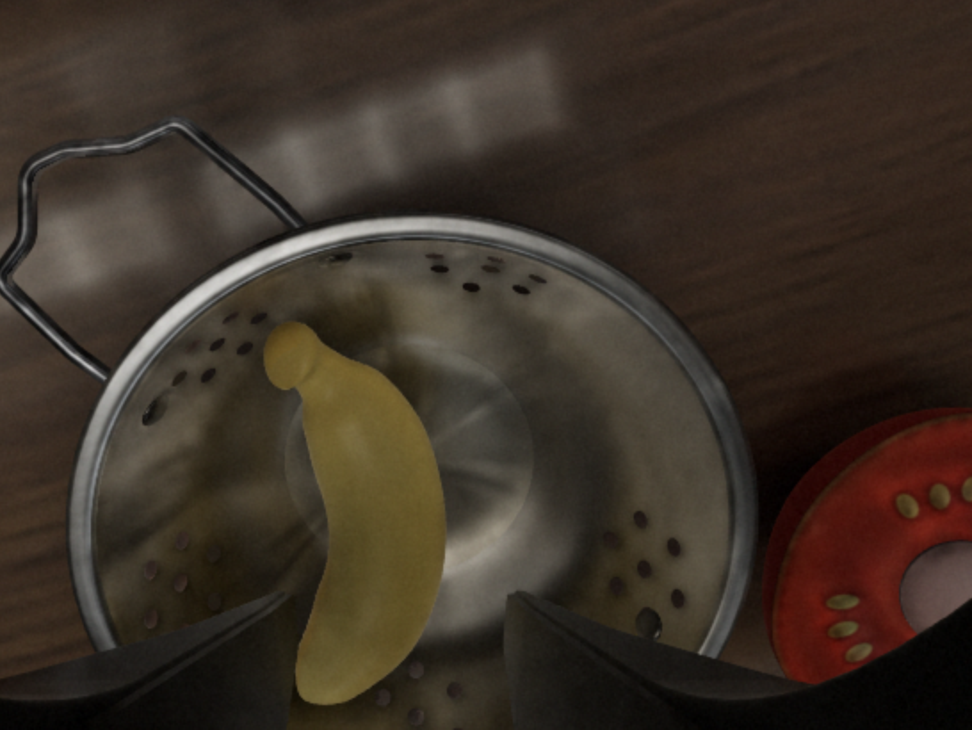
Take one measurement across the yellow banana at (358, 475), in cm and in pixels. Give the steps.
Physical size ≈ 5.4 cm
Edges: (346, 358), (379, 681)
Size in the image = √((379 − 346)² + (681 − 358)²) = 325 px
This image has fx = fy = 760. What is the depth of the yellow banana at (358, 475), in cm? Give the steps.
Depth = focal length × physical size ÷ size in the image = 760 × 5.4 ÷ 325 = 12.6 cm
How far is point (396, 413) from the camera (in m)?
0.122
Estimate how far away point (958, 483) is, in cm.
12.0
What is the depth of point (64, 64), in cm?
12.7
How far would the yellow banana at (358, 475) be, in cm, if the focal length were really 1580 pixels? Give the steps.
Depth = focal length × physical size ÷ size in the image = 1580 × 5.4 ÷ 325 = 26.3 cm
